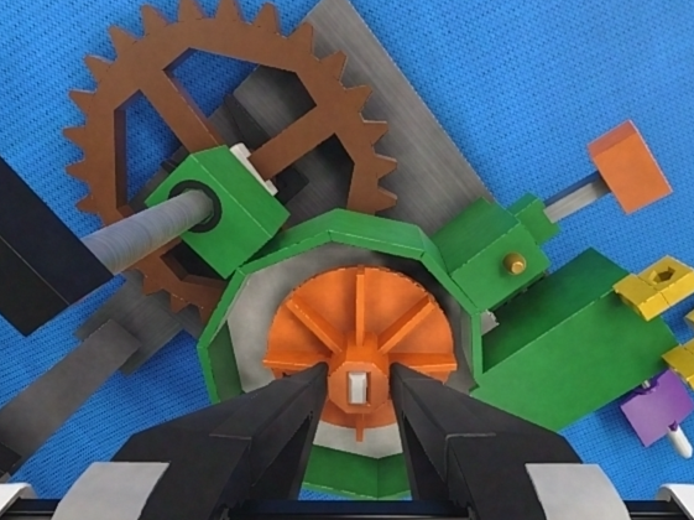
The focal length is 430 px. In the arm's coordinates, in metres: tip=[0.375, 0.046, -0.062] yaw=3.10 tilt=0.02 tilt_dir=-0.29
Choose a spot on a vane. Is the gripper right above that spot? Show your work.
Vane: pixel (646, 417)
Where the gripper would land: (361, 337)
Error right in the picture ≈ 0.158 m
Error up in the picture ≈ -0.065 m
Picture right, in the arm's axes = (cos(yaw), sin(yaw)) = (cos(3.10), sin(3.10)) = (-0.999, 0.042)
Picture up, in the arm's axes = (-sin(yaw), cos(yaw)) = (-0.042, -0.999)
Move = error right * picture right + error up * picture up = 0.158 * (-0.999, 0.042) + (-0.065) * (-0.042, -0.999) = (-0.155, 0.072) m
Goal = tip + move = (0.375, 0.046) + (-0.155, 0.072) = (0.220, 0.118) m
Distance to move = sqrt((-0.155)^2 + 0.072^2) = 0.171 m
Lined up (within 0.02 m)? 0.171 >= 0.02, so no
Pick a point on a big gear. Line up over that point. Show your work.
Big gear: pixel (135, 65)
Where the gripper would land: (361, 337)
Error right in the picture ≈ -0.086 m
Error up in the picture ≈ 0.104 m
Picture right, in the arm's axes = (cos(yaw), sin(yaw)) = (cos(3.10), sin(3.10)) = (-0.999, 0.042)
Picture up, in the arm's axes = (-sin(yaw), cos(yaw)) = (-0.042, -0.999)
Move = error right * picture right + error up * picture up = -0.086 * (-0.999, 0.042) + 0.104 * (-0.042, -0.999) = (0.082, -0.108) m
Goal = tip + move = (0.375, 0.046) + (0.082, -0.108) = (0.457, -0.062) m
Distance to move = sqrt(0.082^2 + (-0.108)^2) = 0.136 m
Lined up already (within 0.02 m)? 0.136 >= 0.02, so no
